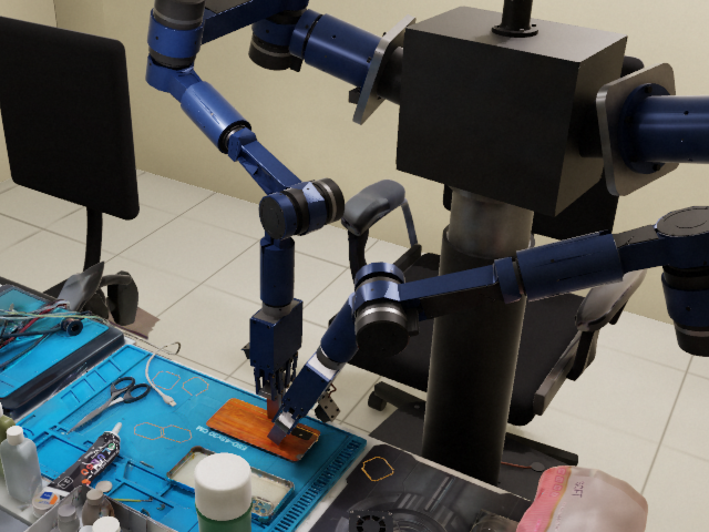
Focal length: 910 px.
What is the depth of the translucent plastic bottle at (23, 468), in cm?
118.8
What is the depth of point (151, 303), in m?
3.24
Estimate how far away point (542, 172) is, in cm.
136.7
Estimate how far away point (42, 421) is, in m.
1.38
